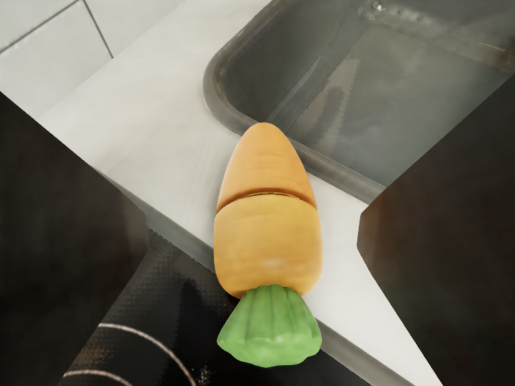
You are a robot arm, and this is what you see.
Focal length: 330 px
1. what's the side-to-side gap from the fingers to the spot at (284, 141)
Right by 12 millimetres
2. what's the side-to-side gap from the fingers to the spot at (302, 82)
Right by 35 millimetres
3. what's the side-to-side gap from the fingers to the spot at (291, 100)
Right by 26 millimetres
4. What's the depth of the spot at (284, 141) in this frame?
125 millimetres
